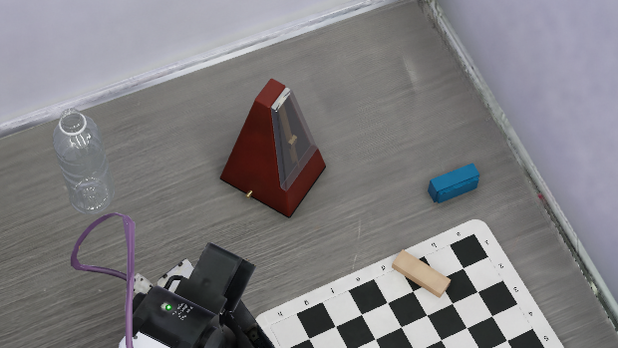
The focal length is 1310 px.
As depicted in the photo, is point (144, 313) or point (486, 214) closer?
point (144, 313)

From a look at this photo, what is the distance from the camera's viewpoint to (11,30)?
1648 mm

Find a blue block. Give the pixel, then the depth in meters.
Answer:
(456, 179), 1.718 meters

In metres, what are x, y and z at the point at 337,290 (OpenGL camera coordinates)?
(0.036, -0.148, -1.670)

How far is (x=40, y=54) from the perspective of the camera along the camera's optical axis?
1715 millimetres

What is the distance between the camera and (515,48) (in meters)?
1.755

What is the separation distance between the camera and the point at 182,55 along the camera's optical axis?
1.858 metres

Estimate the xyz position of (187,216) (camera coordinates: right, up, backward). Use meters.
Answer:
(-0.158, -0.056, -1.717)

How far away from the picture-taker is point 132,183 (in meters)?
1.738

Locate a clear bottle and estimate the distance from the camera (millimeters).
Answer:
(94,198), 1668 millimeters

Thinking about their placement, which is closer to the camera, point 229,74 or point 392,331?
point 392,331

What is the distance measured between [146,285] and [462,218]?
481 mm

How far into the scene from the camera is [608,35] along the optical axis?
150.2cm

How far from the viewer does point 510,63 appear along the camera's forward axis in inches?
70.39

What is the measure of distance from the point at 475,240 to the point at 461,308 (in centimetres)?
9.9

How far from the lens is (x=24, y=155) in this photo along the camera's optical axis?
5.755ft

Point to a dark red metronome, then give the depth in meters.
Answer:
(253, 177), 1.696 meters

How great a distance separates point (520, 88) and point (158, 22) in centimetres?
49.8

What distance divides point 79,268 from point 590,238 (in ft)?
2.336

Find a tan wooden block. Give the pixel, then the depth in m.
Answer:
[432,275], 1.668 m

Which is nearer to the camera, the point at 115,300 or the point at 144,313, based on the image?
the point at 144,313
